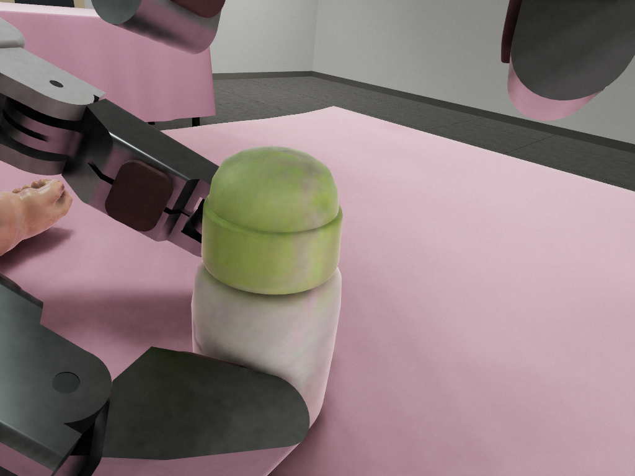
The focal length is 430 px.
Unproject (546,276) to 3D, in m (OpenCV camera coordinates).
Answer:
(0.146, 0.024, 0.272)

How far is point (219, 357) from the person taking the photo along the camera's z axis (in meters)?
0.122

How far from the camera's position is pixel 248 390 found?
0.112 m

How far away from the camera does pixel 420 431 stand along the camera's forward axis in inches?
6.29

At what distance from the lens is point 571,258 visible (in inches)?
11.71

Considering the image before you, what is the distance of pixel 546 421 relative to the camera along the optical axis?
17.0 centimetres

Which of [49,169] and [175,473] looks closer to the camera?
[175,473]

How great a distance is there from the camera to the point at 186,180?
0.175 meters

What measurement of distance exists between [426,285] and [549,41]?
0.181m

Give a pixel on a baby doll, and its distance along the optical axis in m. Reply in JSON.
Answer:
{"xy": [30, 207], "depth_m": 0.230}

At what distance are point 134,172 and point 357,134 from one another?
0.413 meters

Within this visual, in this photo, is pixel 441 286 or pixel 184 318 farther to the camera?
pixel 441 286

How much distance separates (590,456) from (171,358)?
0.155m

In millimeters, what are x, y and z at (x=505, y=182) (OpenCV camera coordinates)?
(190, -56, 433)

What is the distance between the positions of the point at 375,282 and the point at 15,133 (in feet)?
0.604

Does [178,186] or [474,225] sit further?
[474,225]

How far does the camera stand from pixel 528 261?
0.944ft

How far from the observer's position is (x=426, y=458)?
150mm
